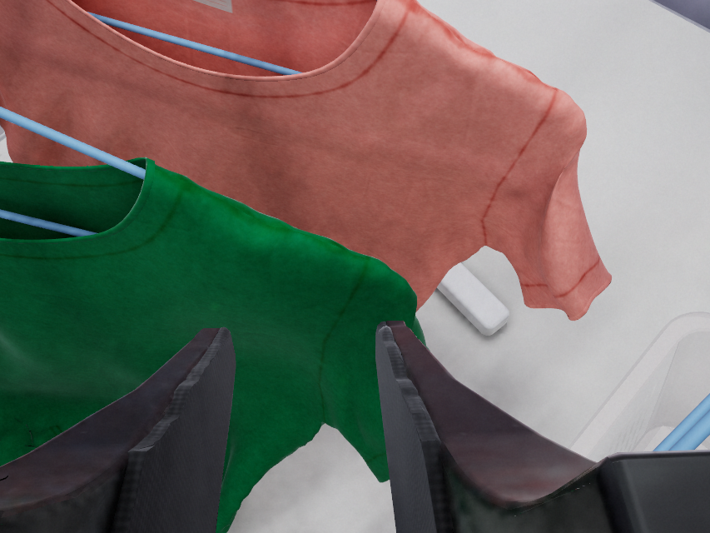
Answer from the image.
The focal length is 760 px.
> Of the two, the blue hanger at (98, 156) and the spot at pixel (151, 296), which one is farther back?
the spot at pixel (151, 296)
> When you look at this photo, can you tell me which of the two, the spot at pixel (421, 315) or the spot at pixel (62, 135), is positioned farther away from the camera that took it?
the spot at pixel (421, 315)
> Need to know how much deeper the spot at pixel (25, 103) is than the spot at pixel (429, 433). Round it. Don't use digits.
forty-one centimetres
